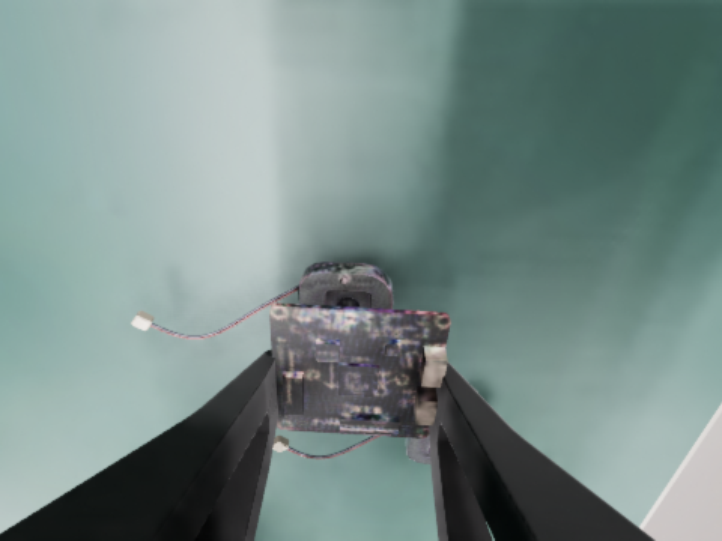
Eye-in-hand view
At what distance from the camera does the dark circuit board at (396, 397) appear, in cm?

10.6 centimeters

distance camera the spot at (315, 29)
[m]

0.101 meters

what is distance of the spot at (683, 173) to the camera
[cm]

11.7 centimeters

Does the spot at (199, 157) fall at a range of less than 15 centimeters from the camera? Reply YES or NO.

YES

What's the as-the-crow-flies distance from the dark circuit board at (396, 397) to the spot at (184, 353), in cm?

8.1 centimeters

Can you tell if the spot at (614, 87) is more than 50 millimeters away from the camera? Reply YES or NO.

YES

